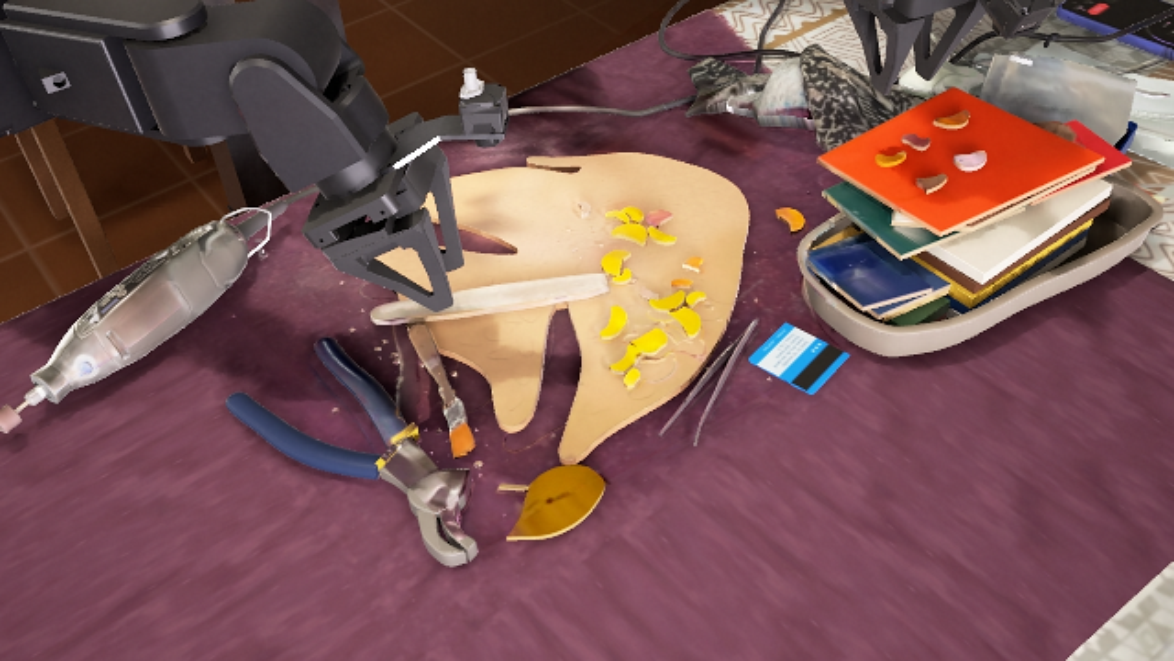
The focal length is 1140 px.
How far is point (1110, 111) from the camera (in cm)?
90.2
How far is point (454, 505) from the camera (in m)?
0.718
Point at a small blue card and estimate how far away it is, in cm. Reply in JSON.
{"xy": [791, 353], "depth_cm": 81.2}
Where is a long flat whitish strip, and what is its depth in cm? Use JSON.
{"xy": [481, 303], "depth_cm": 85.3}
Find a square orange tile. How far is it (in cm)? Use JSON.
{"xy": [1018, 147], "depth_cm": 86.2}
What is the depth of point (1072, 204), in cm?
83.4
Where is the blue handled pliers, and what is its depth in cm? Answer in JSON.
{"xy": [431, 502], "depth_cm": 71.9}
